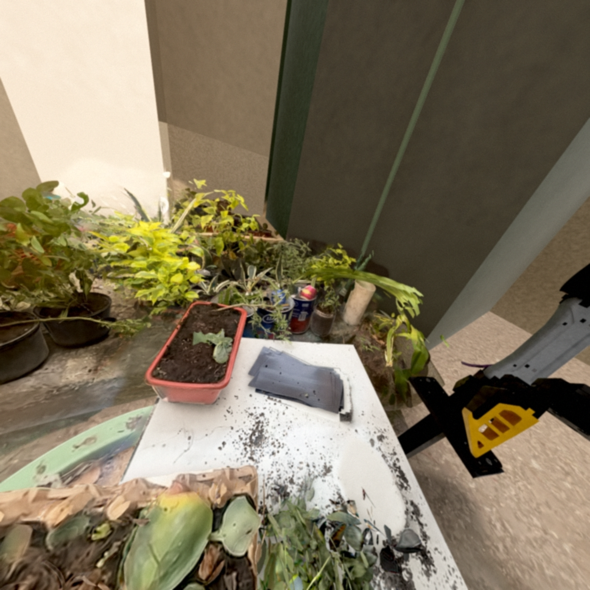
distant one of the spot at (293, 314), the green cutting at (224, 351): spot at (293, 314)
farther from lens, the spot at (15, 356) or the spot at (300, 586): spot at (15, 356)
depth at the spot at (301, 61) (mm): 1116
the spot at (471, 288) ↔ the green cutting at (224, 351) distance (mm): 1170
the spot at (301, 61) → the spot at (300, 586) length (mm): 1889
camera range to the spot at (322, 28) (mm): 913
the spot at (40, 548) / the spot at (293, 314) distance (mm): 740
